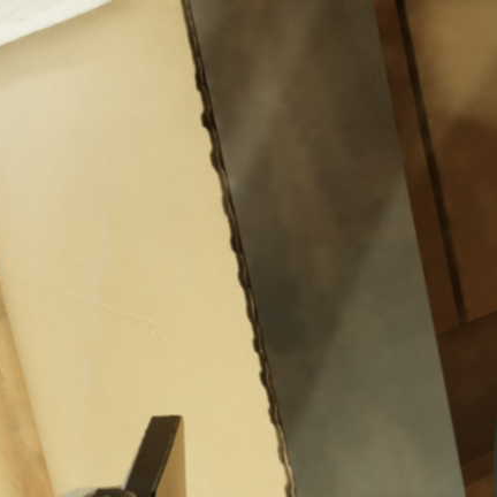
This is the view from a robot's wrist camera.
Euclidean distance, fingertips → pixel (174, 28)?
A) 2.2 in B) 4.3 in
B)
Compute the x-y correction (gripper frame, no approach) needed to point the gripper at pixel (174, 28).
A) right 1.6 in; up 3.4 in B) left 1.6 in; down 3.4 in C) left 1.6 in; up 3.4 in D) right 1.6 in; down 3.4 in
C)
